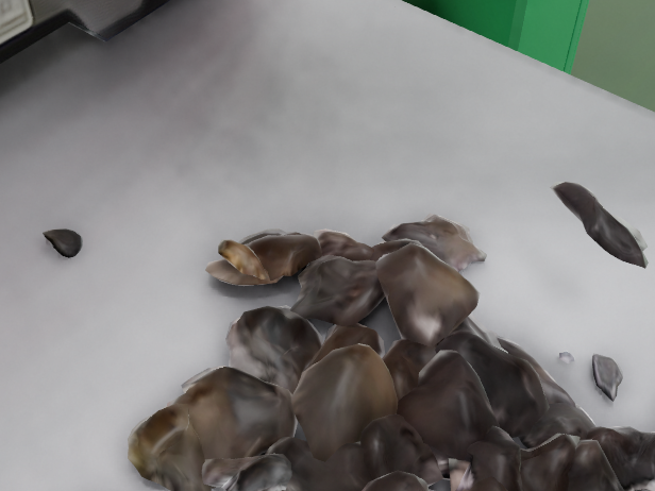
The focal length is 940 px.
Operator: Please tell me the depth of the point at <555, 166> as seen from the camera.
Robot: Relative to the camera, the point at <555, 166> sits at a depth of 15.6 inches.
Operator: camera to the point at <255, 124> distance pls
Robot: Relative to the camera, the point at <255, 124> sits at a depth of 16.2 inches.
Operator: Given the point at <325, 234> and the point at <312, 28>, return the one farther from the camera.
Robot: In this photo, of the point at <325, 234> and the point at <312, 28>, the more distant one is the point at <312, 28>.
Operator: I want the depth gap: how far behind the point at <425, 456> is the point at <346, 11>?
Robot: How much farther the point at <346, 11> is than the point at <425, 456> from the camera: 6.8 inches.
Operator: I need the actual distance from the point at <555, 166> to the point at <312, 28>, not the on-screen one.
Robot: The distance from the point at <555, 166> to the point at <312, 28> is 5.5 inches.
Operator: How far is the point at <346, 11> located from the point at <255, 124>?
Robot: From the point at <346, 11> to the point at <255, 124> it is 3.7 inches.
Operator: Report the point-to-point distance between the point at <464, 333> and the point at <425, 456>.
Robot: Going straight from the point at <464, 333> to the point at <425, 456> covers 1.7 inches.
